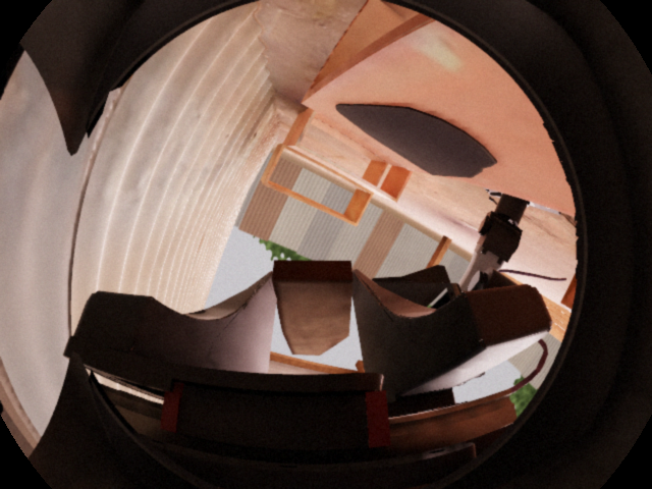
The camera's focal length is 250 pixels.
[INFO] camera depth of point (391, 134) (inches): 6
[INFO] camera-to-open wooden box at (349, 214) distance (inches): 41
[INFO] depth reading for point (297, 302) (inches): 6
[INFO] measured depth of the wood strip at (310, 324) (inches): 7
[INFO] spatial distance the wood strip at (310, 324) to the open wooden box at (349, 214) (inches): 35
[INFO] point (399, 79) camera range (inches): 4
